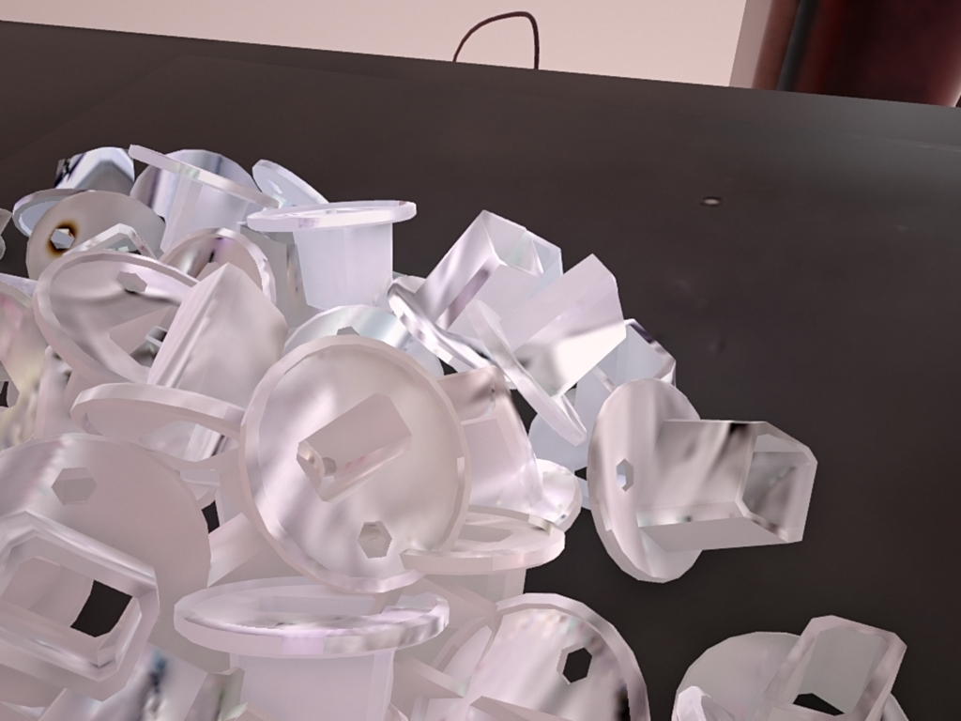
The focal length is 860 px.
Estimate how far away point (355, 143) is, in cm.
28.2
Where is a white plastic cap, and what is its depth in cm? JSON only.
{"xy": [546, 344], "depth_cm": 14.9}
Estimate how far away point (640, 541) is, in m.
0.136
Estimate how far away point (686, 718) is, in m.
0.095
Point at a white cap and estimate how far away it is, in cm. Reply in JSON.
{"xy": [360, 243], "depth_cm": 16.7}
